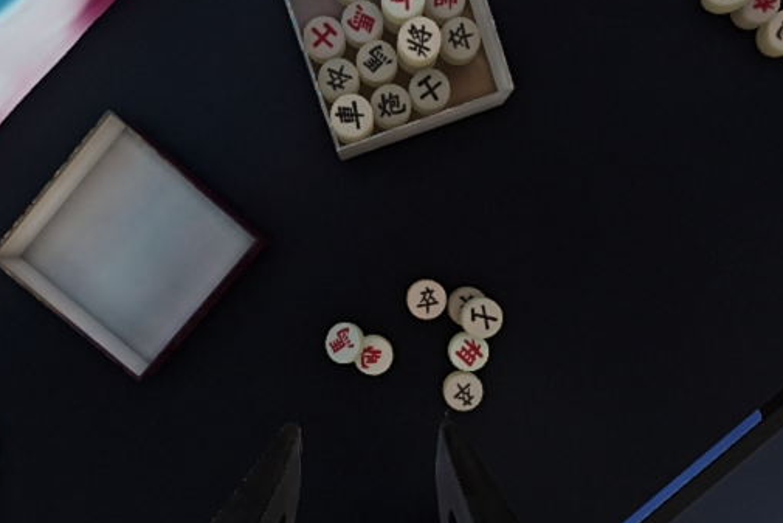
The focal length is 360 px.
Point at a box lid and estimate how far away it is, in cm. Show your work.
Pixel: (138, 244)
Edge pixels: (49, 181), (207, 312)
Apparent span = sqrt((207 - 49)^2 + (312 - 181)^2) = 205 px
Real span: about 12.9 cm
Depth = focal length * real span / apparent span = 360 * 12.9 / 205 = 22.7 cm
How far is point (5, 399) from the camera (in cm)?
25.4
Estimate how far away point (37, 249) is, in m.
0.24
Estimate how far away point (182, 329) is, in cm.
23.2
